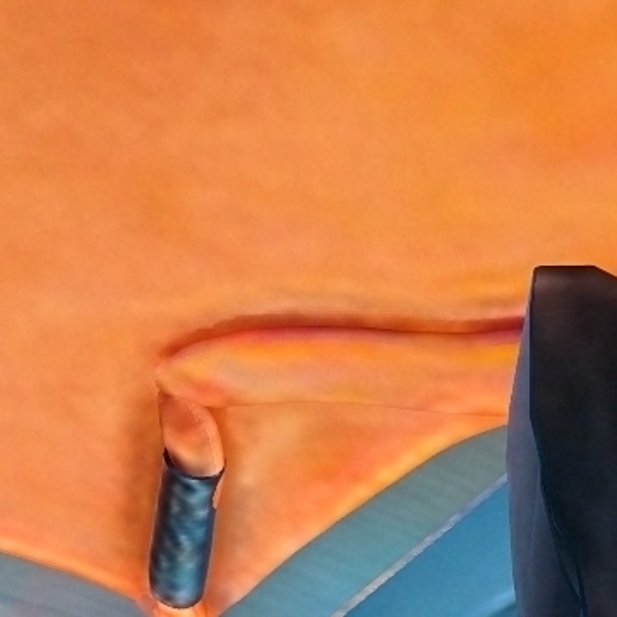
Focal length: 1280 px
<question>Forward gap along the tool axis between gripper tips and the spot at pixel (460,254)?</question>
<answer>8.2 cm</answer>
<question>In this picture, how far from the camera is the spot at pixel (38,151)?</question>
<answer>21.4 cm</answer>
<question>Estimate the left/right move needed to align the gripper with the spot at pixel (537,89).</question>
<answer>Right: 4.1 cm</answer>
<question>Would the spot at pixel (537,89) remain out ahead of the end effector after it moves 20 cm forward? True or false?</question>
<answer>False</answer>
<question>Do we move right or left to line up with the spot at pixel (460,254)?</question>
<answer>Right</answer>
